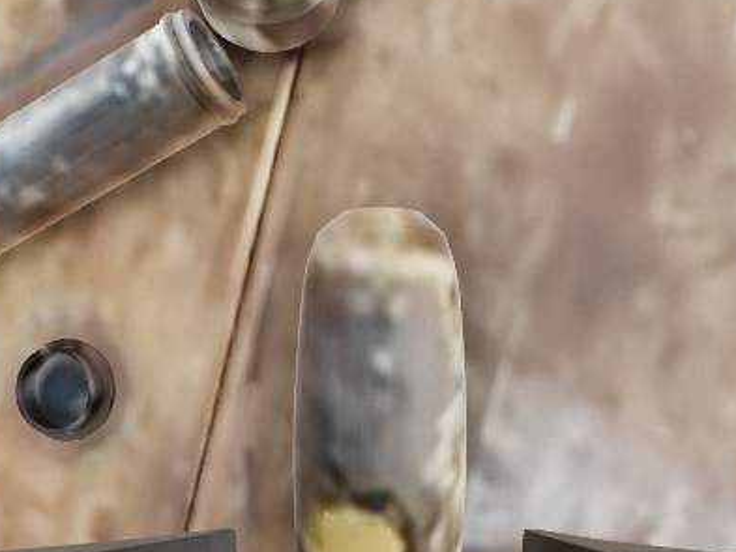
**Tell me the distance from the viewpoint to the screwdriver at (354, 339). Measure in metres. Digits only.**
0.132

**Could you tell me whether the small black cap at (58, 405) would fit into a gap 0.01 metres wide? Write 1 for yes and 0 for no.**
0

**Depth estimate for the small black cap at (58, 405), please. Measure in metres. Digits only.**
0.179

